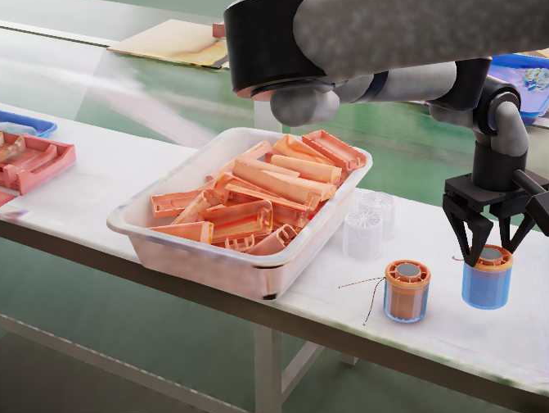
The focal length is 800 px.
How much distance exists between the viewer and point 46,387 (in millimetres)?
1996

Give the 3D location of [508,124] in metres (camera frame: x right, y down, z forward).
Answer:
(0.239, -0.084, 0.821)

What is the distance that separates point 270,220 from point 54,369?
48.61 inches

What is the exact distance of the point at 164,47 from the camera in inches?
77.56

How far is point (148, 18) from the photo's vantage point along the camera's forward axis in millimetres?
2205

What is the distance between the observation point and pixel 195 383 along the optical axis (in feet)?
6.581

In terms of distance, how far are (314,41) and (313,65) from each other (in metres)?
0.018

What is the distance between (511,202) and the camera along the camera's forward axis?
2.894ft

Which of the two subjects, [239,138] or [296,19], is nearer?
[296,19]

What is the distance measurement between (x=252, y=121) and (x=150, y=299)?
903 millimetres

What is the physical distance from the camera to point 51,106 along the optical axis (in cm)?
166.8

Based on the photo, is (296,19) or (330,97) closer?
(296,19)

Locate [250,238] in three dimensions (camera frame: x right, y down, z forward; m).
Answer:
(-0.031, 0.042, 1.046)

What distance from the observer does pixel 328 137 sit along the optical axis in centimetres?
126.0

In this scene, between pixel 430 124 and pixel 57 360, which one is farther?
pixel 57 360

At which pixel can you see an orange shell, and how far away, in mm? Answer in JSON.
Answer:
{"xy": [320, 138], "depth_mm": 1275}

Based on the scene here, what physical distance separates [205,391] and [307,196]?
106.6 cm

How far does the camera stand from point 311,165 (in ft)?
3.833
